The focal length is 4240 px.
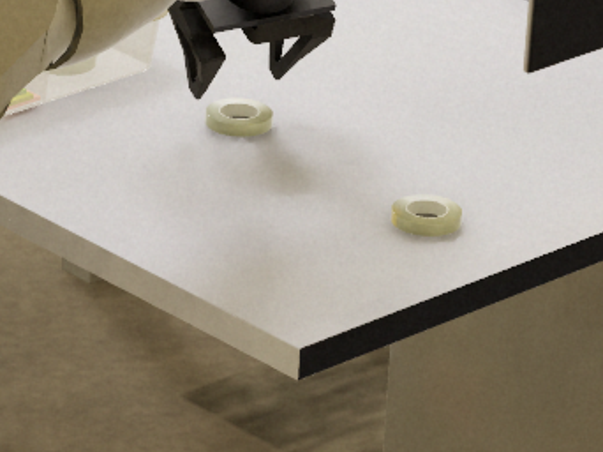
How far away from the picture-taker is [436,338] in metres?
3.806

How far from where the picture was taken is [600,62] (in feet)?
11.194

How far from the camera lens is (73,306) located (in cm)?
457.0

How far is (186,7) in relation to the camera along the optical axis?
10.444ft

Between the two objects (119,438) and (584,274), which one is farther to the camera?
(119,438)

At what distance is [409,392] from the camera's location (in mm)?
3852

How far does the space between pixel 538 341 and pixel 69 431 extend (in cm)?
75.2

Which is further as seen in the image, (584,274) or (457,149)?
(584,274)

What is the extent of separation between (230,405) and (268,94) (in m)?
1.102

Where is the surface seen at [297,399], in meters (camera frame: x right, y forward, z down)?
(-0.005, 4.398, 0.180)

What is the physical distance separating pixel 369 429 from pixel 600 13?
4.527 ft

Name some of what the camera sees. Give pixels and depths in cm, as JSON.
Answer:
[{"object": "tape roll", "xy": [242, 126], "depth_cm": 323.4}]

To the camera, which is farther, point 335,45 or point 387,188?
point 335,45

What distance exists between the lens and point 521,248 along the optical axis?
10.119 ft

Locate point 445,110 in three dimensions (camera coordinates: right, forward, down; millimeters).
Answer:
(112, 3307, -90)

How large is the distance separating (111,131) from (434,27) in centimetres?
35.1

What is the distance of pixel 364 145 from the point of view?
3.237 m

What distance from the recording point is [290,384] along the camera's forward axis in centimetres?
443.0
